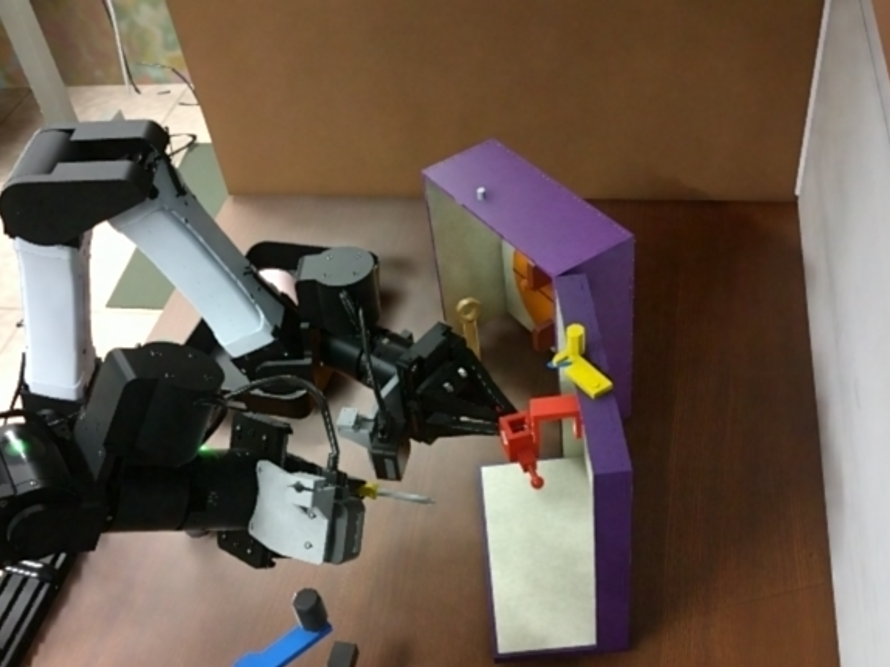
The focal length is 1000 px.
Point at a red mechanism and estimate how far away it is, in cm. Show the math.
Position in the image: (520, 427)
Opposite edges: (512, 414), (532, 486)
Size in the image = √((532 − 512)² + (486 − 414)²) = 75 px
Physical size ≈ 6.4 cm
Distance from the camera = focal length × physical size ÷ size in the image = 1000 × 6.4 ÷ 75 = 85.3 cm
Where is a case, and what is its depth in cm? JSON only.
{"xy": [586, 520], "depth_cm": 97.4}
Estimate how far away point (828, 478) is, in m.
0.957
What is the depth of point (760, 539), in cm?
94.7
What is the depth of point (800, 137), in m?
1.240
